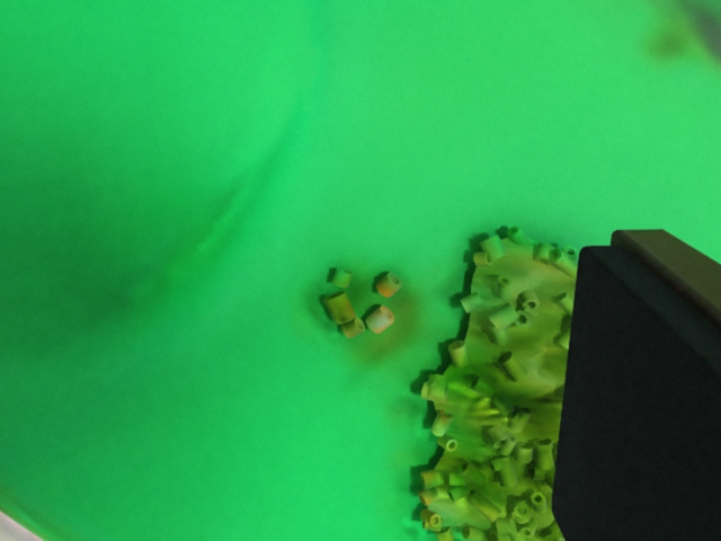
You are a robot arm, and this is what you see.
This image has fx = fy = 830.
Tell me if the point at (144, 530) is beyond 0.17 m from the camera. yes
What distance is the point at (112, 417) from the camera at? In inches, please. It's 8.4 in away.
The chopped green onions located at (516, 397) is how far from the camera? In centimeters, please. Maybe 20.9 cm.
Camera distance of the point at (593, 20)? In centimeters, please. It's roughly 19.7 cm from the lens.
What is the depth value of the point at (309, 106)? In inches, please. The depth is 7.7 in.
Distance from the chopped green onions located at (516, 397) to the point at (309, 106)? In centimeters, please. Just about 8.8 cm.
